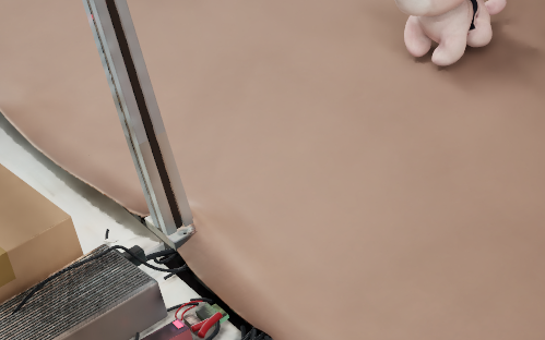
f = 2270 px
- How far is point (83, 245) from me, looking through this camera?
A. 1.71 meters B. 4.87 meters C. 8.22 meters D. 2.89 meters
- D.
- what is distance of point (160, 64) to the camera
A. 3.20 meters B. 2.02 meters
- A.
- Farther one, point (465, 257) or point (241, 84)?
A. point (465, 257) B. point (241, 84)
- B.
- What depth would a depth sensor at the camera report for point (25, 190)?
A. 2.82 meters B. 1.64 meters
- A.
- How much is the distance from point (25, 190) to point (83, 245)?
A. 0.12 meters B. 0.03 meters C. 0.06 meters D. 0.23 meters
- A.
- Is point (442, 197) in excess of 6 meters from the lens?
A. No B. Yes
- A.
